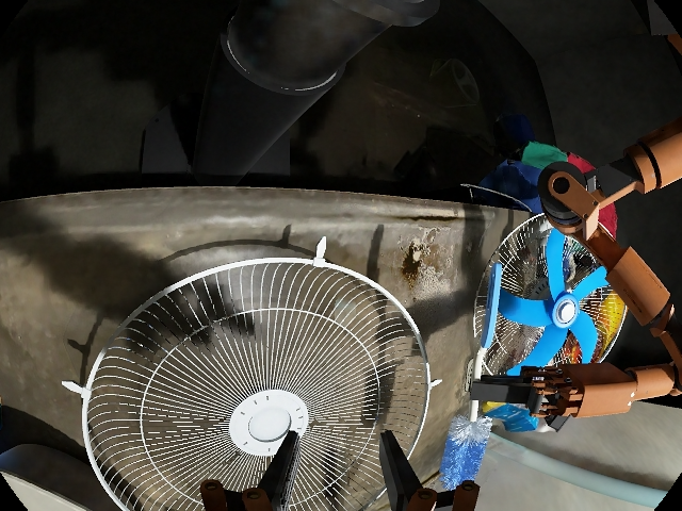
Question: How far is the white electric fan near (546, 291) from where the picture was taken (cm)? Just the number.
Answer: 50.2

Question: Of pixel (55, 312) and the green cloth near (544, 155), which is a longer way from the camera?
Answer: green cloth near (544, 155)

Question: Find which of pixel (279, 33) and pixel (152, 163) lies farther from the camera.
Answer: pixel (152, 163)

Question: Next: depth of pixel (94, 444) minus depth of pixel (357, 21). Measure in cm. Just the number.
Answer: 2.7

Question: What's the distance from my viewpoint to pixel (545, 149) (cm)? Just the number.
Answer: 78.6

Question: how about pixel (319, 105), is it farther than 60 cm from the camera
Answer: yes

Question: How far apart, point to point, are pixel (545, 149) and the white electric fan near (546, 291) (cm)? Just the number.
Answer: 62.7

